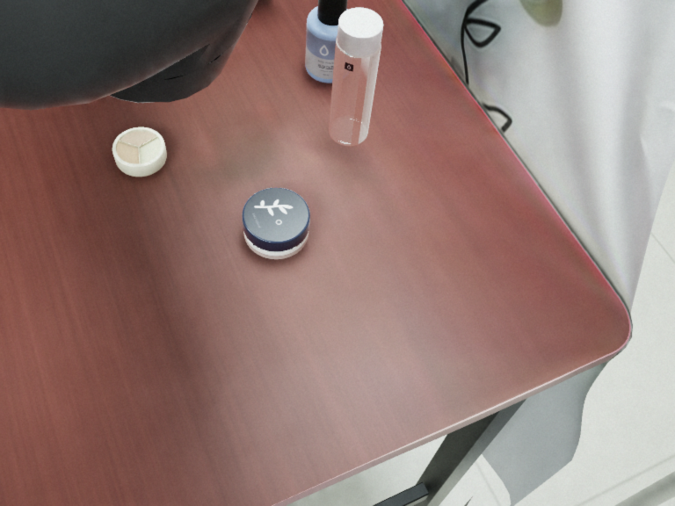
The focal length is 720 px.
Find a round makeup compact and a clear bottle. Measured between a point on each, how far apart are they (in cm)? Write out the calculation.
Round makeup compact: at (142, 152), depth ~ 62.6 cm
Clear bottle: at (345, 91), depth ~ 60.6 cm
Offset across the image ~ 18.2 cm
Depth offset = 62.6 - 60.6 = 2.0 cm
Straight-line distance = sqrt(offset across the image**2 + depth offset**2) = sqrt(18.2**2 + 2.0**2) = 18.3 cm
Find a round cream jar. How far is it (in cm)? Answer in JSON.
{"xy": [268, 255], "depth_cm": 59.2}
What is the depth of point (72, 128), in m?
0.656
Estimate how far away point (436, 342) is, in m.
0.568
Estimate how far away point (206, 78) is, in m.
0.289
